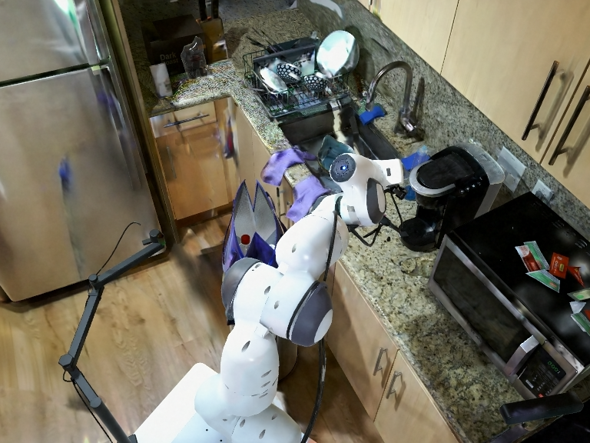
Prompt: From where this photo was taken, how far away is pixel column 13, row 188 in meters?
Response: 2.11 m from the camera.

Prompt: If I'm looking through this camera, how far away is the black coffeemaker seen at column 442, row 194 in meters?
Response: 1.54 m or so.

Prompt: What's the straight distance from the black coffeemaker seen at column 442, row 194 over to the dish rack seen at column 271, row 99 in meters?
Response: Around 1.04 m, point to point.

